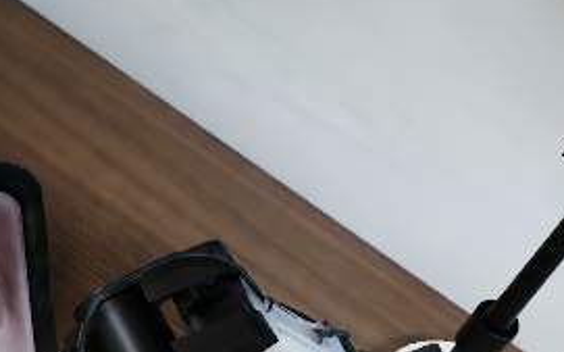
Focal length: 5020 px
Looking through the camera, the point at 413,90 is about 4.3m away.
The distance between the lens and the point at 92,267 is 4.3m.
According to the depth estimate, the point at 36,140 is 4.3m from the camera.
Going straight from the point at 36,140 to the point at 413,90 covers 0.3m.
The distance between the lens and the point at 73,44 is 4.4m.
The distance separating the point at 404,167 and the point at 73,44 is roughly 0.3m.
